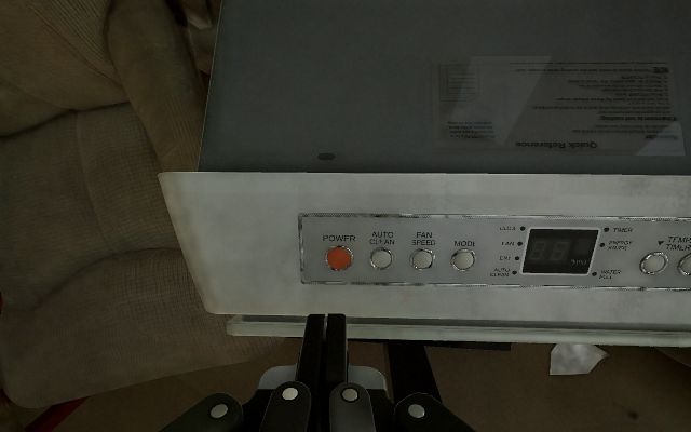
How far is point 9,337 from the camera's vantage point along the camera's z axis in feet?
2.120

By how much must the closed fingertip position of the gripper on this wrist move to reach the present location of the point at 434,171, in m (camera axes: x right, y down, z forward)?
(0.063, -0.077, 0.074)

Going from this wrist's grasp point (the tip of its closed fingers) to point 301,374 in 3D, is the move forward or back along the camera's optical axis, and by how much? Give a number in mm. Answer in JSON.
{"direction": "back", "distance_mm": 35}

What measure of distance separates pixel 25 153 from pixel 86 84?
8.66 inches

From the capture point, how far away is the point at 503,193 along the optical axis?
0.689 ft

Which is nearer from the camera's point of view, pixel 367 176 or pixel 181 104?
pixel 367 176

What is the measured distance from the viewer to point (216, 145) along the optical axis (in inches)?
9.14

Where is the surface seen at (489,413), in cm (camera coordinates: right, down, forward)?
(44.7, 61.1, 112.7)

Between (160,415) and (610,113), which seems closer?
(610,113)

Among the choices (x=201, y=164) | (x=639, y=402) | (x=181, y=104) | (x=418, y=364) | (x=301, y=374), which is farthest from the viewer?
(x=639, y=402)

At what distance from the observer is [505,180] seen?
0.679 ft

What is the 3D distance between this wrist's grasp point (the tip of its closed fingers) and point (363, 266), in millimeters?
84

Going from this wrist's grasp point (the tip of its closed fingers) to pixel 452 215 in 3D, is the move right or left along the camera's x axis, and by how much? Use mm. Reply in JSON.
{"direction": "right", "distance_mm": 71}

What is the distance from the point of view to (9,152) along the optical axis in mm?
631

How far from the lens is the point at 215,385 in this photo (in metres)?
1.146

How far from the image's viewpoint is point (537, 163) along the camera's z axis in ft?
0.730

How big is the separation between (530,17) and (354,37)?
0.380ft

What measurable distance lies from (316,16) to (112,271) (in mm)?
594

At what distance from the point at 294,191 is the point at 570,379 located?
48.99 inches

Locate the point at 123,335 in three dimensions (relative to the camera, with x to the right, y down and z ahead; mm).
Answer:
(-380, 204, 623)

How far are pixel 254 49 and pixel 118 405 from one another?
53.33 inches

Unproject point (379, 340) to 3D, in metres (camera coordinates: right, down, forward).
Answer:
(0.097, 0.355, 1.033)

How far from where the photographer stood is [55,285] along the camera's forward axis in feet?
2.120

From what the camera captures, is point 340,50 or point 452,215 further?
point 340,50

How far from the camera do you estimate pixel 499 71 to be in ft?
0.763

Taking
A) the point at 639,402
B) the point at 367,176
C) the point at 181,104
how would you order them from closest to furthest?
the point at 367,176, the point at 181,104, the point at 639,402

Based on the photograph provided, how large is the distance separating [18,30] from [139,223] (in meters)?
0.313
